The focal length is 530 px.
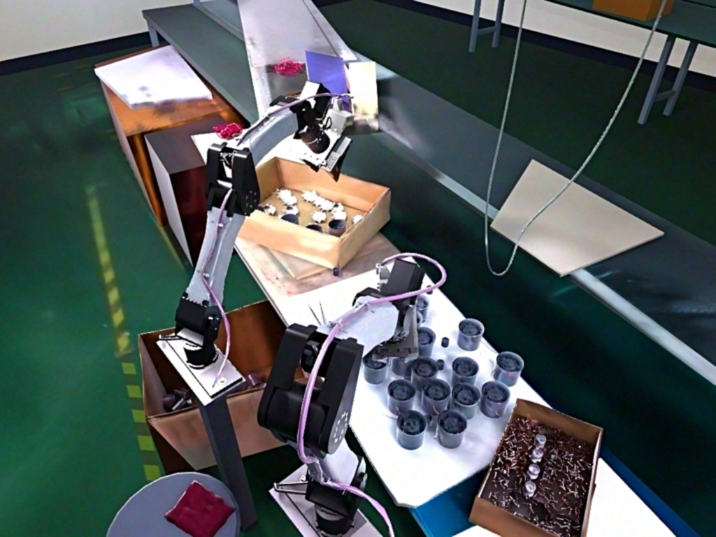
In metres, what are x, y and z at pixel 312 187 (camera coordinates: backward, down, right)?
(-1.670, -0.256, -0.145)

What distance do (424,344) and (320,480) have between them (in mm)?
497

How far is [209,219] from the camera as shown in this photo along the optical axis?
105.7 cm

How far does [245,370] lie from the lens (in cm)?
206.8

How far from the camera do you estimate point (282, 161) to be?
5.500ft

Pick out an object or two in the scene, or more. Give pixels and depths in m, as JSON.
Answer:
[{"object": "red cloth", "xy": [201, 507], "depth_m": 1.209}, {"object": "stool", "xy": [148, 509], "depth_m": 1.218}]

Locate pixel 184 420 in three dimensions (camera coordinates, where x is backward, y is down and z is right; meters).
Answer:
(-1.512, 0.436, -0.498)

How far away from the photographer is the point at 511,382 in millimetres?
1101

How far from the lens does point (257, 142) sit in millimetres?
1051

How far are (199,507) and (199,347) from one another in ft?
1.33

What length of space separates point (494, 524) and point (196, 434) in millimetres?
952

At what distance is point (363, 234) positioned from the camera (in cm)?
145.9

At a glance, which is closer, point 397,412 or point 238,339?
point 397,412

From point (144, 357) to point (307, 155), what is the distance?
892 mm

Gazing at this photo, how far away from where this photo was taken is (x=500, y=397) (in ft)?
3.44

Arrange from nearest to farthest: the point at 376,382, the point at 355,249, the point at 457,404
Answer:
1. the point at 457,404
2. the point at 376,382
3. the point at 355,249

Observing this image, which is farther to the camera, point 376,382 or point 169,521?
point 169,521

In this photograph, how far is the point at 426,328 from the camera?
3.859ft
